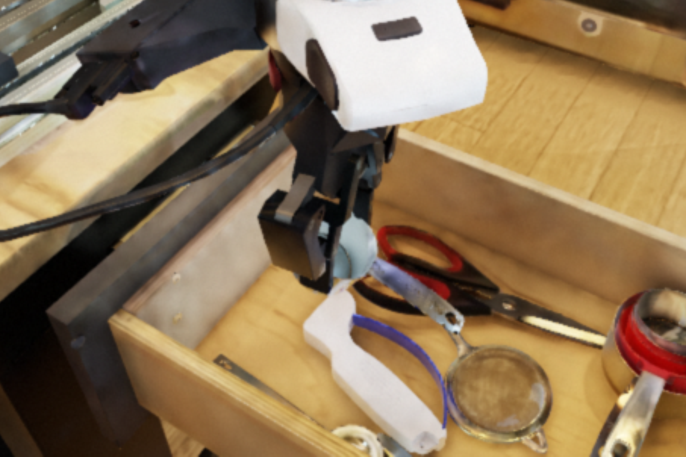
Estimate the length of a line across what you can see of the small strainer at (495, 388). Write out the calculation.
True size ≈ 7.2 cm
Opposite edges: (485, 441), (504, 345)
Apparent size = √((504 − 485)² + (441 − 345)²) = 98 px
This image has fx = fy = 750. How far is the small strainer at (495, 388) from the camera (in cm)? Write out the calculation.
Depth = focal length × true size ÷ apparent size = 750 × 7.2 ÷ 98 = 55.1 cm
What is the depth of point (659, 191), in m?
1.556
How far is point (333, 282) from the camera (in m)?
0.463
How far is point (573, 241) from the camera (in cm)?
58.7
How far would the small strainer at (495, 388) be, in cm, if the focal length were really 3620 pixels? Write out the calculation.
Depth = focal length × true size ÷ apparent size = 3620 × 7.2 ÷ 98 = 266.0 cm
